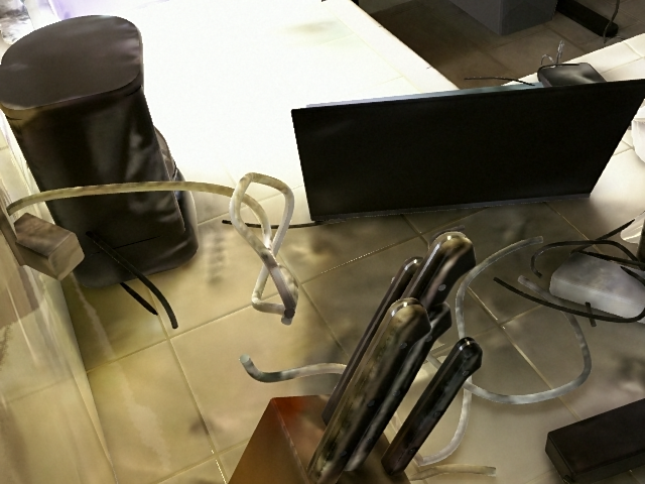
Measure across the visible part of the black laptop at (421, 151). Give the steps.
Physical size ≈ 32.6 cm
Edge pixels: (300, 162), (623, 134)
Size in pixels = √((623 - 300)² + (162 - 134)²) = 324 px
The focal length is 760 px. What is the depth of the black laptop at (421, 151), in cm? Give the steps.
Distance = focal length · physical size / size in pixels = 760 · 32.6 / 324 = 76.5 cm
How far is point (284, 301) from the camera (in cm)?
48.7
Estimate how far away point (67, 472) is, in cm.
46.1
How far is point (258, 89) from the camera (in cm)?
113.0
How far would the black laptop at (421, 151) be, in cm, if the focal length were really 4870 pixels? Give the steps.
Distance = focal length · physical size / size in pixels = 4870 · 32.6 / 324 = 490.0 cm
